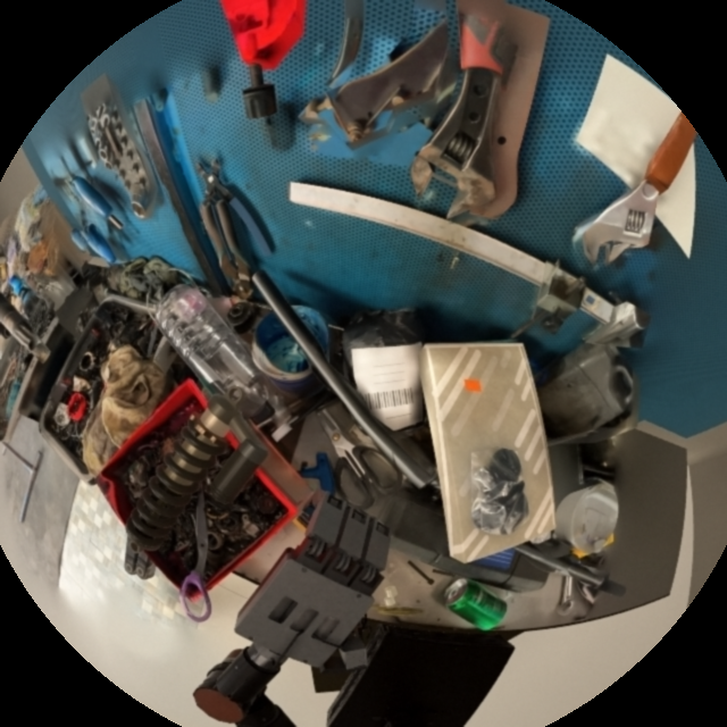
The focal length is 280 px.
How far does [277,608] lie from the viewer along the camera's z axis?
7.38 inches

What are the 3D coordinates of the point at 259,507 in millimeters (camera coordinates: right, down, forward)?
(-128, 177, 298)

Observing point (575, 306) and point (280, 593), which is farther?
point (575, 306)

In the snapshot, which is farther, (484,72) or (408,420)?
(408,420)

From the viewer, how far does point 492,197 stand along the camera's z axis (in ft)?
0.611

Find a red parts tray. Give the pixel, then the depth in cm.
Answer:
(155, 435), 30.5 cm

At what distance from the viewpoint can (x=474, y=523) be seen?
9.57 inches

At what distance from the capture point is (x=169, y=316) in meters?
0.321

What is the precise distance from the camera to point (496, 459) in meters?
0.268

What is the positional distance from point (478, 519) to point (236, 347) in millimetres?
383

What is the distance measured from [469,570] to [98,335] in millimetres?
886

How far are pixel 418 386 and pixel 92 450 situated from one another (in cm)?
54.4

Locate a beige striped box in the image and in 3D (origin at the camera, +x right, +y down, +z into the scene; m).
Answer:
(476,399), at (0.134, 0.042, 0.312)

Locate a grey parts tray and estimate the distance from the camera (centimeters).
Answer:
(75, 465), 30.8 centimeters

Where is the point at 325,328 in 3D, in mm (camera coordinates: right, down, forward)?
(-56, -51, 406)

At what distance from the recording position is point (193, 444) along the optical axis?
0.806 ft

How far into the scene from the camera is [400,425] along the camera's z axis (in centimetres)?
34.9

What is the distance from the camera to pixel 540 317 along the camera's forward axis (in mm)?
299

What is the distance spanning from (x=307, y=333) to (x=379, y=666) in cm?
102.5

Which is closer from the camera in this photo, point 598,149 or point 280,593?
point 598,149
